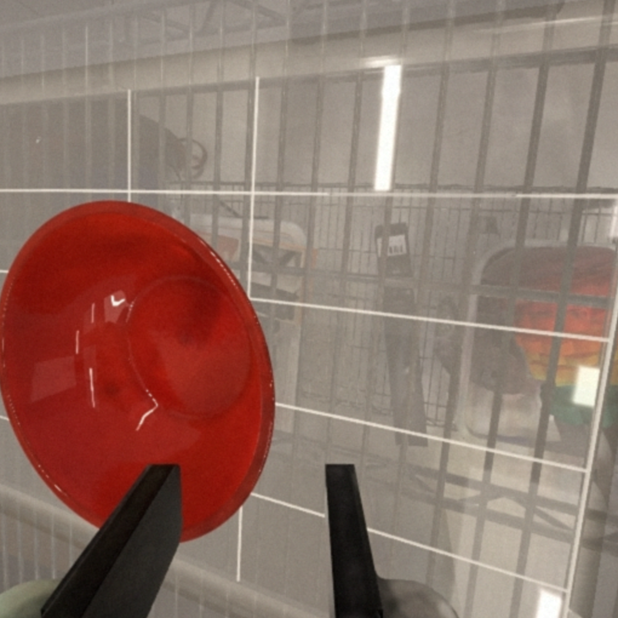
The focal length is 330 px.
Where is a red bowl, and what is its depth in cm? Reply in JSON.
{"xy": [141, 307], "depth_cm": 20.7}
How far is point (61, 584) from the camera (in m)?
0.05
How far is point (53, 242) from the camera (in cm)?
16.1
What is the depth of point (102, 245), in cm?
17.3
